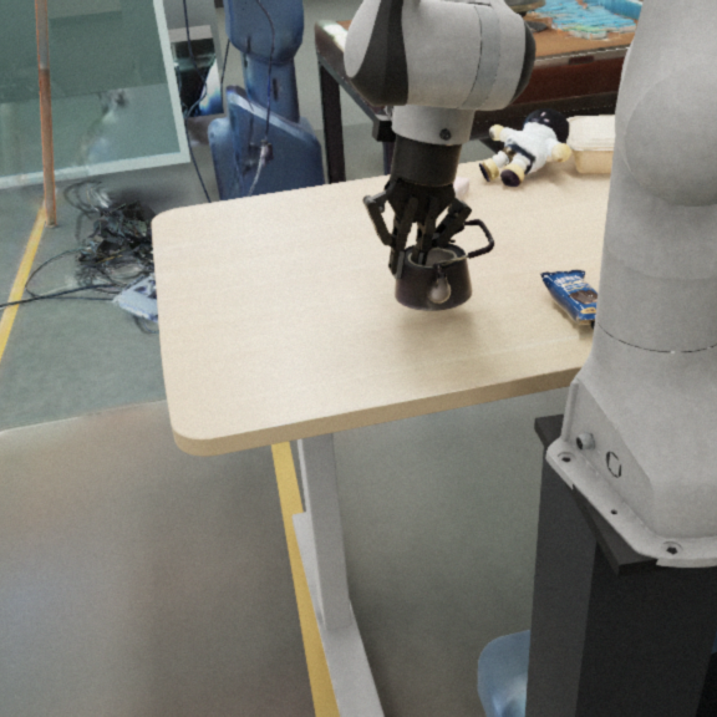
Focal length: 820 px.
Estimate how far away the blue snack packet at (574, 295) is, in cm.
101.4
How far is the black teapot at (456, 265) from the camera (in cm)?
99.5
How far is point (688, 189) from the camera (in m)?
0.530
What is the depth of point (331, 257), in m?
1.218
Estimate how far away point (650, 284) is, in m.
0.643
